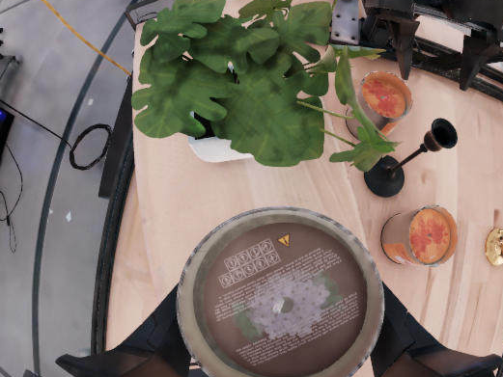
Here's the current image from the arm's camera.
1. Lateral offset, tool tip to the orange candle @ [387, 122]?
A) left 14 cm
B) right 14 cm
B
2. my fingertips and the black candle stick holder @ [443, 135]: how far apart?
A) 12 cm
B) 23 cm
B
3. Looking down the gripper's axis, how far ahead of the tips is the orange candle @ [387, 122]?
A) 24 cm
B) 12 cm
A
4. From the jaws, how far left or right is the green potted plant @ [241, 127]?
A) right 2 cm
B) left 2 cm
B
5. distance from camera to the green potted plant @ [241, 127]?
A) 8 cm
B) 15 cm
B
